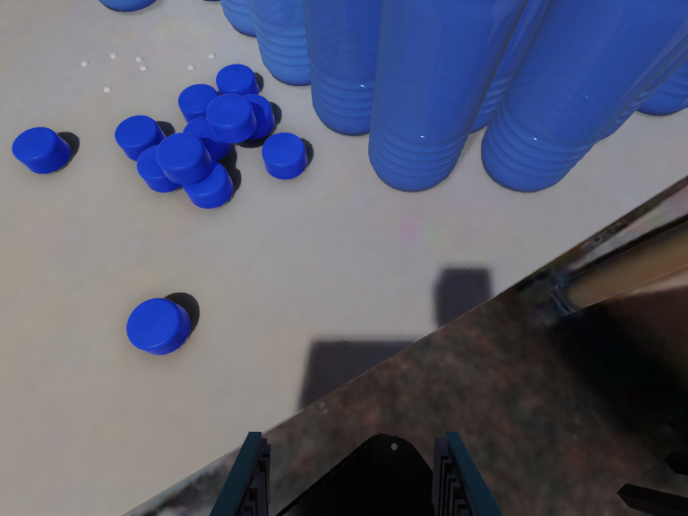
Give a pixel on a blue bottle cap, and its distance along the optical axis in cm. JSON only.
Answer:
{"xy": [161, 331], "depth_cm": 19.1}

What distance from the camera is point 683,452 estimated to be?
39.81 inches

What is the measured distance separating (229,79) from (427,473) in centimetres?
73.5

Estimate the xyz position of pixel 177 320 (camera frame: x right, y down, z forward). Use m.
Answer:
(-0.087, 0.033, 0.194)

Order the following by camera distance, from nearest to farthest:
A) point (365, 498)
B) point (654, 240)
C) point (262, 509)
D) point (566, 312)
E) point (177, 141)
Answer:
1. point (262, 509)
2. point (177, 141)
3. point (365, 498)
4. point (654, 240)
5. point (566, 312)

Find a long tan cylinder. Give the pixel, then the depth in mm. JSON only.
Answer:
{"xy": [645, 261], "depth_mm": 827}

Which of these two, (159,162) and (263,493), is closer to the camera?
(263,493)

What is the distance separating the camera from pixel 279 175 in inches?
9.53

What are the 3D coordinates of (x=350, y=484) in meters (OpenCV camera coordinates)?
(0.013, 0.426, 0.695)

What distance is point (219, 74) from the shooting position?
0.266m

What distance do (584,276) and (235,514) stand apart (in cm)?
116.9

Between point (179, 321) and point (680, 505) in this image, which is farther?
point (680, 505)

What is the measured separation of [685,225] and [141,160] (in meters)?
0.956

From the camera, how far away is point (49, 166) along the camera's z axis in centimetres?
24.3

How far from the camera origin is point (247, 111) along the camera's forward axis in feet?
0.747

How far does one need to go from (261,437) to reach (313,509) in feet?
2.288

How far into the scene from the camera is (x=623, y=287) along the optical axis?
0.923 metres

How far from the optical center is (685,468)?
3.219 feet

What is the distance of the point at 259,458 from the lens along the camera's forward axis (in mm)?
104
